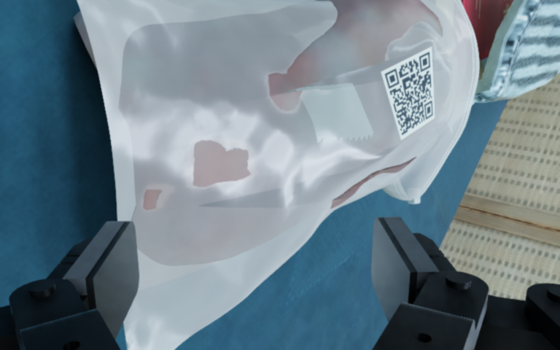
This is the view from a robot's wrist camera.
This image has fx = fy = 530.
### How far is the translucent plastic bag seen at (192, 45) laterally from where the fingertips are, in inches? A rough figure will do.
1 to the left

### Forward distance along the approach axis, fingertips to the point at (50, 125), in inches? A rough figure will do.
4

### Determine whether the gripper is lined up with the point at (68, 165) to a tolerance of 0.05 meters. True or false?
False.

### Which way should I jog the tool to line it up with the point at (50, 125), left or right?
left

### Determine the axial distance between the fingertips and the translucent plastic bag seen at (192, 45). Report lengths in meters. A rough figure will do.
0.10

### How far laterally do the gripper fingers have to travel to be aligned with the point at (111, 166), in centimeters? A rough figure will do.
7 to the left

